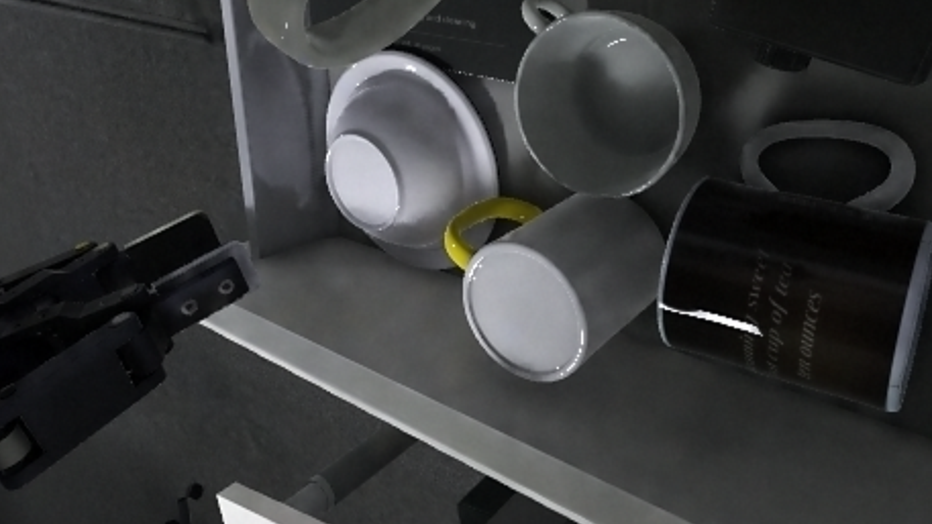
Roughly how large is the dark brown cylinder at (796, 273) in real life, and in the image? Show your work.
Real span ≈ 12.3 cm
Edges: (771, 376), (835, 120)
Span in the image = √((835 - 771)² + (376 - 120)²) = 264 px
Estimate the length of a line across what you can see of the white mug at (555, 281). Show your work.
Real span ≈ 9.7 cm
Edges: (552, 205), (561, 379)
Span in the image = √((561 - 552)² + (379 - 205)²) = 174 px
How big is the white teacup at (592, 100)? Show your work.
Real span ≈ 9.9 cm
Edges: (516, 82), (697, 125)
Span in the image = √((697 - 516)² + (125 - 82)²) = 186 px
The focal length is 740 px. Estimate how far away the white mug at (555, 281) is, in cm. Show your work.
Distance from the camera = focal length · real span / span in the image = 740 · 9.7 / 174 = 41.3 cm
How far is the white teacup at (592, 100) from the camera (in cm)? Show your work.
Distance from the camera = focal length · real span / span in the image = 740 · 9.9 / 186 = 39.4 cm
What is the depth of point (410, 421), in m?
0.41
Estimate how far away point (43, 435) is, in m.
0.23
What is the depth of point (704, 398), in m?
0.40
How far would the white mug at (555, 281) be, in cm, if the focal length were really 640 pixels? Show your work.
Distance from the camera = focal length · real span / span in the image = 640 · 9.7 / 174 = 35.7 cm
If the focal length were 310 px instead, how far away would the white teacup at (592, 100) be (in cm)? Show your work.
Distance from the camera = focal length · real span / span in the image = 310 · 9.9 / 186 = 16.5 cm
